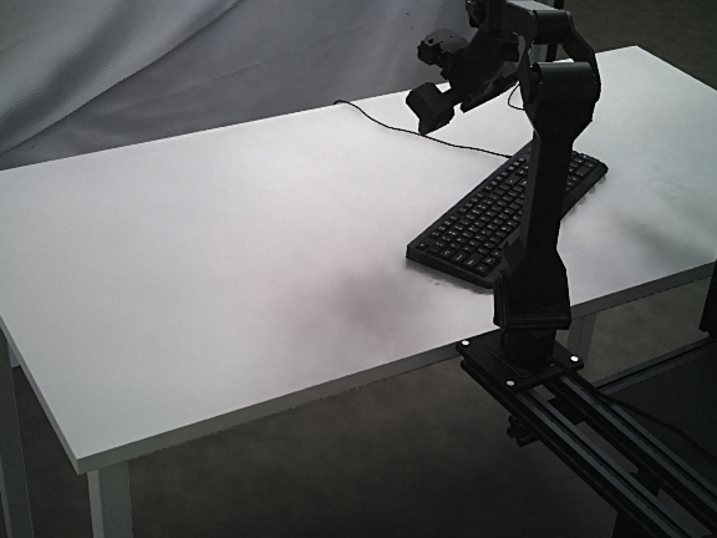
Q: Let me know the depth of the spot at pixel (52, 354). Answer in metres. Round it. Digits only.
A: 1.5
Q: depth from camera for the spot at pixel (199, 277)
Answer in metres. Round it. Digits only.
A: 1.7
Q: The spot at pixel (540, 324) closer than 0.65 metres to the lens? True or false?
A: false
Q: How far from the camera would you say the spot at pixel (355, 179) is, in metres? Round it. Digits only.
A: 1.9
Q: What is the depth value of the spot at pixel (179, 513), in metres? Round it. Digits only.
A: 2.3
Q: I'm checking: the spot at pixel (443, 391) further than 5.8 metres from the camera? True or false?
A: false
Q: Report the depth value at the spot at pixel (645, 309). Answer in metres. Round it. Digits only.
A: 3.0
